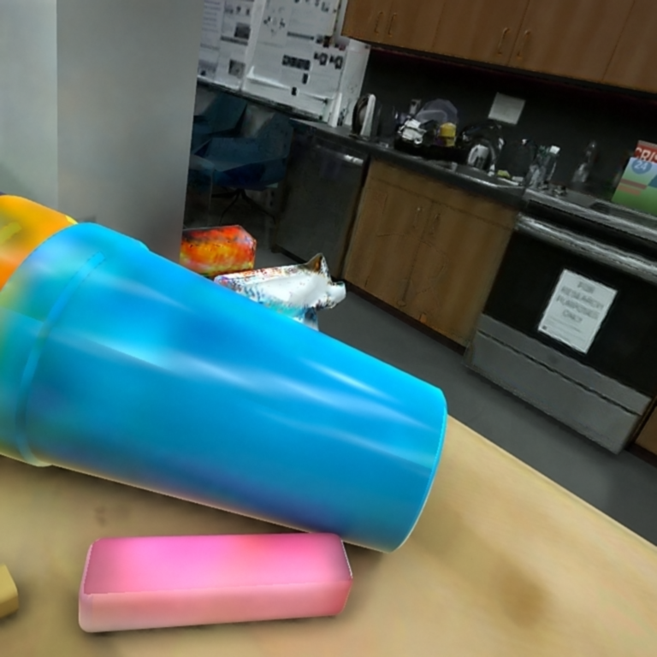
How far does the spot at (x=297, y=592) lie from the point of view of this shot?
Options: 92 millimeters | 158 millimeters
158 millimeters
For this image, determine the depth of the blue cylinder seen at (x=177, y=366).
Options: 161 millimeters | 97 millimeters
161 millimeters
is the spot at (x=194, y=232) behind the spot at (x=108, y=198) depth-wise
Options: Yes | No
Yes
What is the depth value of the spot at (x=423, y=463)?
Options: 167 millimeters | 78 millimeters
167 millimeters
